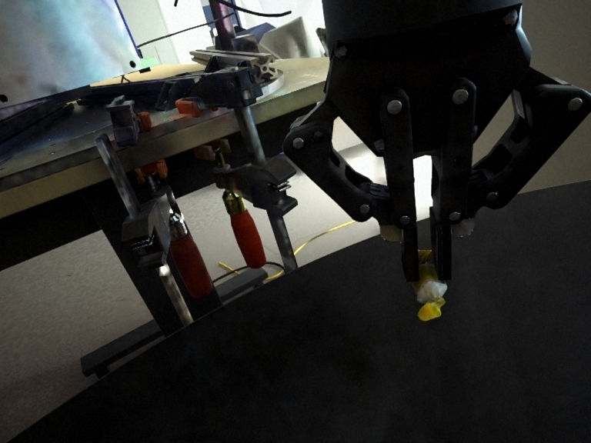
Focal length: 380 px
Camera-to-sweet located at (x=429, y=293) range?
205 mm
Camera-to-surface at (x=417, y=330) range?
213 mm
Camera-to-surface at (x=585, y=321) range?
196 mm
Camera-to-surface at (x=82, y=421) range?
208 mm
